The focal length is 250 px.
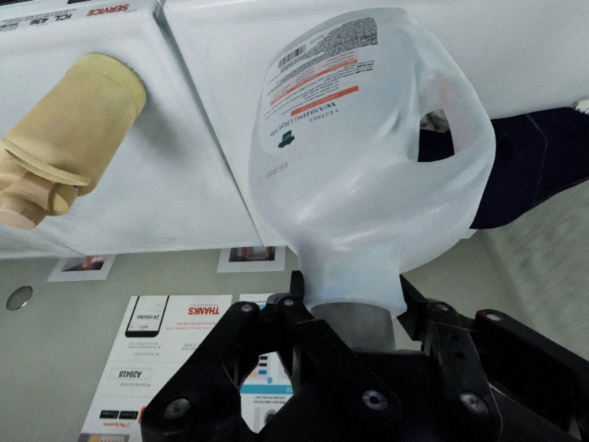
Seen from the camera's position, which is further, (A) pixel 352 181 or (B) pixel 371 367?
(A) pixel 352 181

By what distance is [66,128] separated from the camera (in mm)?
282

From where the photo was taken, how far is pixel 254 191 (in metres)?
0.17

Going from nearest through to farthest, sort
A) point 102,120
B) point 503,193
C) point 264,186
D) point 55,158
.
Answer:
point 264,186 → point 55,158 → point 102,120 → point 503,193

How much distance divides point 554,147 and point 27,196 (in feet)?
2.36

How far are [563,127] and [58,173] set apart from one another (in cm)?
68.5

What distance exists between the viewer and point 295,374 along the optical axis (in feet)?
0.31

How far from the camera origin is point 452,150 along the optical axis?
0.36 m

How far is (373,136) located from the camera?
145 mm

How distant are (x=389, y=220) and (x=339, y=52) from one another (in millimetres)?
158

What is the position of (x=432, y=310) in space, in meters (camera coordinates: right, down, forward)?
(0.062, 0.040, 0.111)

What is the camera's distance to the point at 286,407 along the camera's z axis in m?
0.07

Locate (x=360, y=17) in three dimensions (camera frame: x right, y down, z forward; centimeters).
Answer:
(6.0, -18.6, 22.5)

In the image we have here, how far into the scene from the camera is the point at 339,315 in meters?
0.12

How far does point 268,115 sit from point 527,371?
222mm

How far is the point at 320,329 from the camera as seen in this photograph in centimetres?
8.8
